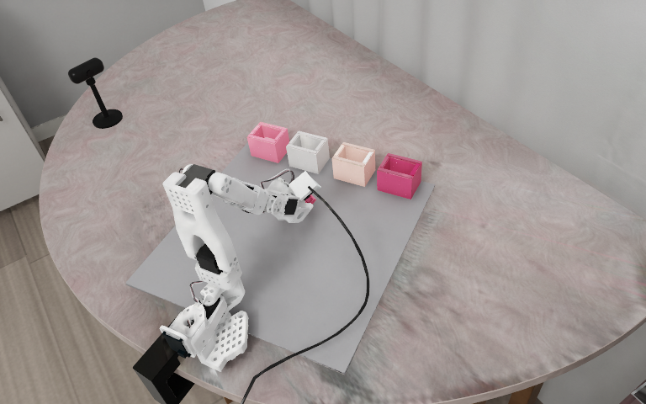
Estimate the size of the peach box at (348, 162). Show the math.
Physical size ≈ 8.3 cm
Opposite edges: (332, 158), (375, 169)
Size in the image = √((375 - 332)² + (169 - 158)²) = 44 px
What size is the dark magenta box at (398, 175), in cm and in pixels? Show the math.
Physical size ≈ 6.8 cm
Opposite edges: (394, 195), (403, 156)
Size in the image = √((403 - 394)² + (195 - 156)²) = 40 px
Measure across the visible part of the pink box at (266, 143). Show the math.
Physical size ≈ 6.7 cm
Opposite edges: (263, 159), (272, 124)
Size in the image = √((272 - 263)² + (159 - 124)²) = 36 px
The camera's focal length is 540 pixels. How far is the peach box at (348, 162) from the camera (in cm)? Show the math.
Distance from the camera = focal length × physical size / size in the image = 540 × 8.3 / 44 = 101.9 cm
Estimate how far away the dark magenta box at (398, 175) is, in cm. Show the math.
Distance from the camera = focal length × physical size / size in the image = 540 × 6.8 / 40 = 91.8 cm
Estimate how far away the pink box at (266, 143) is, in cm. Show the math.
Distance from the camera = focal length × physical size / size in the image = 540 × 6.7 / 36 = 100.5 cm
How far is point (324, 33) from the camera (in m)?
1.369
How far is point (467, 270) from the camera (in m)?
0.818
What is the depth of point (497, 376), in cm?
69.7
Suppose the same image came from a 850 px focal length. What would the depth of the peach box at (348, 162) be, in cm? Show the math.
Distance from the camera = focal length × physical size / size in the image = 850 × 8.3 / 44 = 160.3 cm
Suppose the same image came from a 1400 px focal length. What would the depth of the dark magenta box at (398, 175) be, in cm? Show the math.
Distance from the camera = focal length × physical size / size in the image = 1400 × 6.8 / 40 = 238.0 cm
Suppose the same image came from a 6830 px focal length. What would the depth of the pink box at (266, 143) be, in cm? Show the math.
Distance from the camera = focal length × physical size / size in the image = 6830 × 6.7 / 36 = 1271.1 cm
